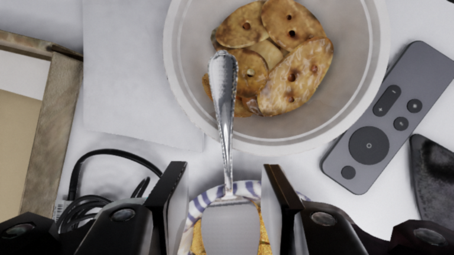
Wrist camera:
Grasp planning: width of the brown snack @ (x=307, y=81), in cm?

around 4 cm

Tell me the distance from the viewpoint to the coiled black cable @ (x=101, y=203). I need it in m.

around 0.21 m

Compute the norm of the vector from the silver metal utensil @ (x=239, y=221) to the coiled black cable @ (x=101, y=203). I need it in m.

around 0.12 m

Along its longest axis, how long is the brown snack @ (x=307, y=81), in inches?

around 3 in

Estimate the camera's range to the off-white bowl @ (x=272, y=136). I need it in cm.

around 18 cm

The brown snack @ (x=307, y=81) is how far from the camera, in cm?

around 21 cm

